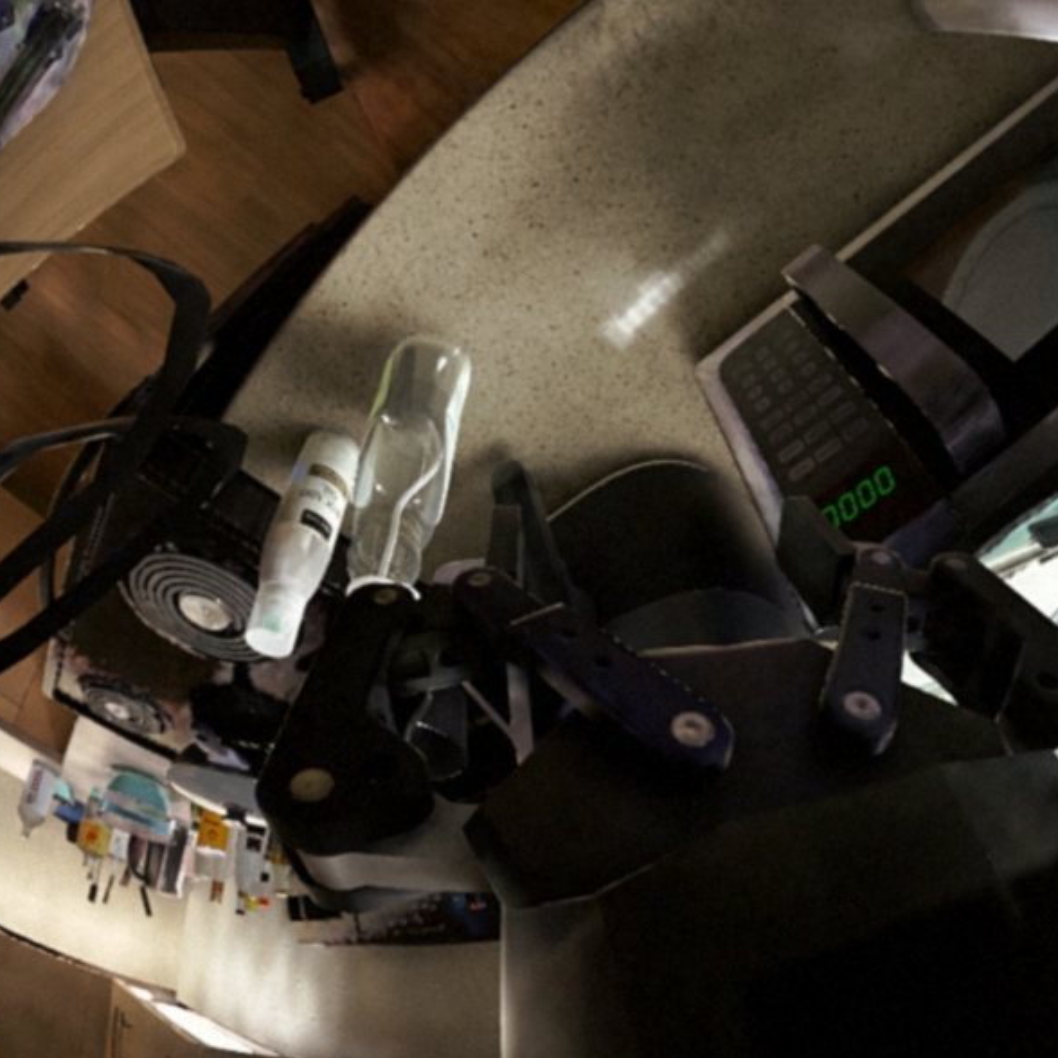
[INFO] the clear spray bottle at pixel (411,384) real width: 58 mm
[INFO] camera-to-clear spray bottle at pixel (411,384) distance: 366 mm
